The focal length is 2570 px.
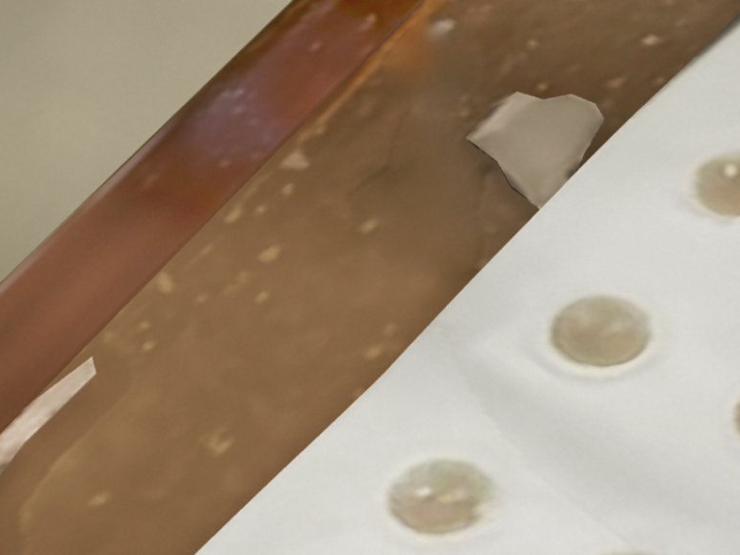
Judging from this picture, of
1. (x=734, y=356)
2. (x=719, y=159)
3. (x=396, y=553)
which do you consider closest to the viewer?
(x=396, y=553)

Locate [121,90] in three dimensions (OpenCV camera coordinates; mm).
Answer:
(-116, -88, 1204)

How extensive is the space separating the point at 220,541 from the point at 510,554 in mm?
42

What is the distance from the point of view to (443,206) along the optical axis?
1.490 ft

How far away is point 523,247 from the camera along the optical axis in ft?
1.365

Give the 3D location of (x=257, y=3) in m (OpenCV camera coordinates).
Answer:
(-0.054, -0.133, 1.245)

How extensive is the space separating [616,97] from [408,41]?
4.2 cm

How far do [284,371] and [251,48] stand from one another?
0.277 feet

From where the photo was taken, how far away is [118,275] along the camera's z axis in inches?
17.55

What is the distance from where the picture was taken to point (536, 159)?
18.05 inches

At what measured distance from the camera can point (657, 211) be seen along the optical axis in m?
0.419

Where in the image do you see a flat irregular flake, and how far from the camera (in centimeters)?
[524, 143], 46.2 centimeters

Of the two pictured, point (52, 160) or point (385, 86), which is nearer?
point (385, 86)

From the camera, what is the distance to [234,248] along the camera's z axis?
449 millimetres

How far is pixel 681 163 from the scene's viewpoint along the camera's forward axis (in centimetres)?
42.8

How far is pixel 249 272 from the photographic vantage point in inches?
17.52

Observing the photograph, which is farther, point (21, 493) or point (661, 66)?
point (661, 66)
